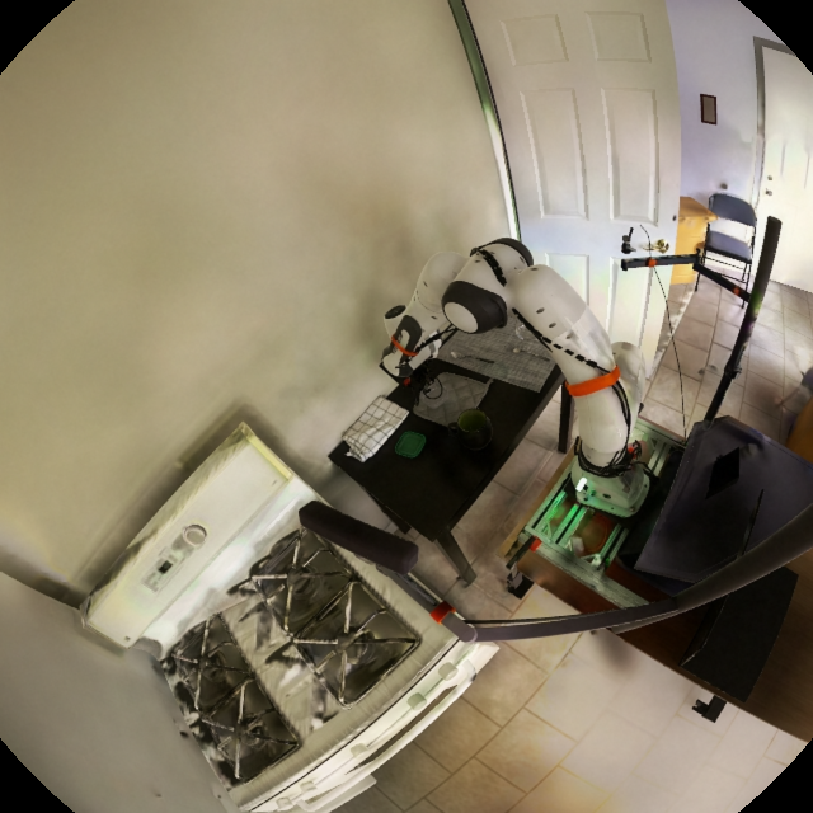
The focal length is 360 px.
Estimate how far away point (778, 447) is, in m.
0.59
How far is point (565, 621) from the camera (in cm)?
37.7
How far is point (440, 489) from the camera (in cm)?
104.2
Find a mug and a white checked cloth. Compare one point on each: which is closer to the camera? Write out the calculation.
Mug: pixel (482, 432), depth: about 100.7 cm
White checked cloth: pixel (376, 427), depth: about 124.0 cm
Compare the depths: 100.7 < 124.0
Closer to the camera: mug
